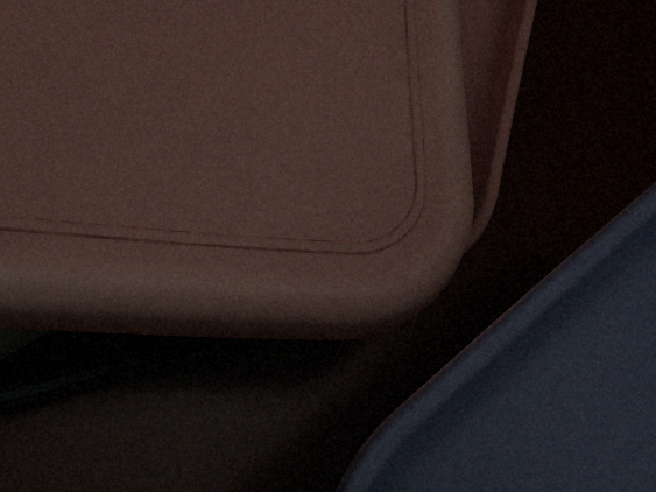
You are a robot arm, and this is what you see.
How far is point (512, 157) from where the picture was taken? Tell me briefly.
The camera is 245 mm from point (512, 157).
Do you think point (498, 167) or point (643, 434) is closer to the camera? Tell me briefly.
Point (643, 434) sits closer.
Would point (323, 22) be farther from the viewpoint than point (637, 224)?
yes
